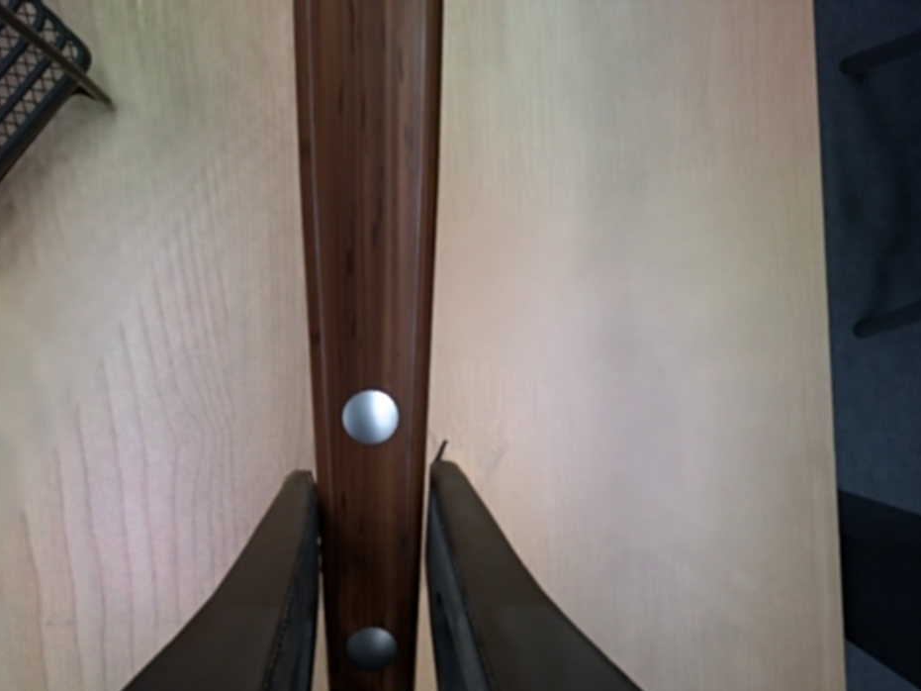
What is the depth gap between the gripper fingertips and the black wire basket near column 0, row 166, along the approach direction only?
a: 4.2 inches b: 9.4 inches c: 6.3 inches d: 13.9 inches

a

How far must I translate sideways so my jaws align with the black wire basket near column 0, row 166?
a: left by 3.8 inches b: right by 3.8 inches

a

